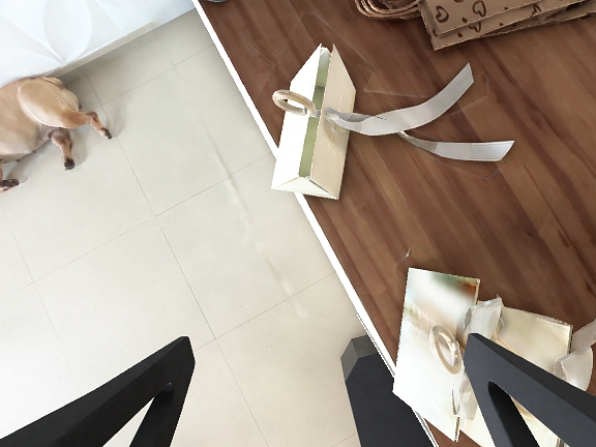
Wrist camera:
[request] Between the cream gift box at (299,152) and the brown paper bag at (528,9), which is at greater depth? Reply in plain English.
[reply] The farther one is the brown paper bag.
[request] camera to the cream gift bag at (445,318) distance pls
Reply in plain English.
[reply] I'd estimate 24.3 cm.
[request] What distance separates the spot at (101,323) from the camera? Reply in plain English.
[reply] Approximately 123.7 cm.
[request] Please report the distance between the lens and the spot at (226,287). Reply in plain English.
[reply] That's 120.7 cm.
